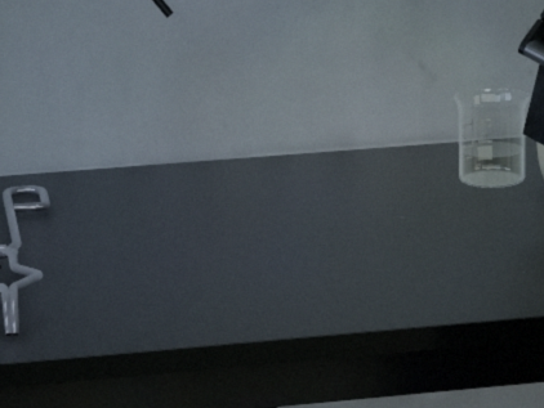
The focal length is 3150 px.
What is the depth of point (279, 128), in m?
2.278
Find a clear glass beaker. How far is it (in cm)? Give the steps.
Location: (481, 122)
Opposite edges: (458, 137), (524, 137)
Apparent size = 524 - 458 = 66 px
Physical size ~ 4.5 cm
Depth = focal length * physical size / apparent size = 3150 * 4.5 / 66 = 214.8 cm
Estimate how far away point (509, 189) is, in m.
2.171
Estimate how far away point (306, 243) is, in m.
2.054
